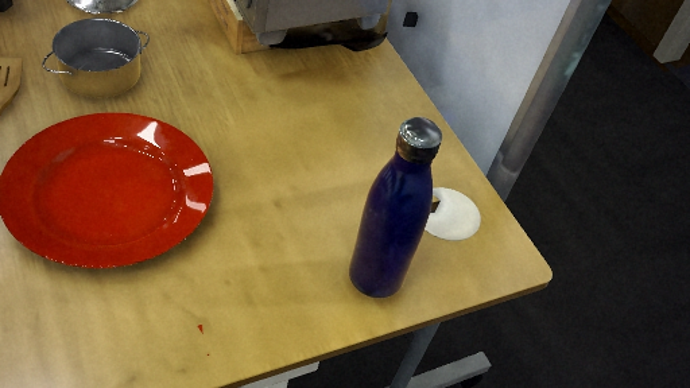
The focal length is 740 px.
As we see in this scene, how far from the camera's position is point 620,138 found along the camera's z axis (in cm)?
251.6

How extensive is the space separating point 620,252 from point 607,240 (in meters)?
0.051

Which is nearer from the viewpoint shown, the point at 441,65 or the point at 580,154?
the point at 441,65

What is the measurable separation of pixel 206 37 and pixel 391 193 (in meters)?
0.553

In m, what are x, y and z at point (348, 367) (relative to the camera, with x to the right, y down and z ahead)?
(0.008, 0.413, 1.775)

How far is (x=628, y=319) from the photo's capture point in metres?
2.005

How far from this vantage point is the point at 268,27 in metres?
1.093

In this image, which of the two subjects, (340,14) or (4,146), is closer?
(4,146)

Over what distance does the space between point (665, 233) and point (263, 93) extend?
62.57 inches

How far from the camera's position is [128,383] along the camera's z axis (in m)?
0.787

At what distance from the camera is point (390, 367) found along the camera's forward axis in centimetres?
179.3

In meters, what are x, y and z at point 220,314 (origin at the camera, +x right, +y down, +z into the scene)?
(-0.144, 0.139, 0.858)

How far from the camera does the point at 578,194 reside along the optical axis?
7.541ft

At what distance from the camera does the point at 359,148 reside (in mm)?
1071

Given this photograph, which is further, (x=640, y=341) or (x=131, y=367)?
(x=640, y=341)

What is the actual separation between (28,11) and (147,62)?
0.216 metres

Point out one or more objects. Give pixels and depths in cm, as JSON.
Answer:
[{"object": "red plate", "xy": [140, 183], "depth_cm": 96.3}, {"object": "dark blue water bottle", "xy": [369, 272], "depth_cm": 86.3}, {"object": "metal pot", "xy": [84, 59], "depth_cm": 110.7}]

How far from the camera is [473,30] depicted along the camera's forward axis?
3.734 feet
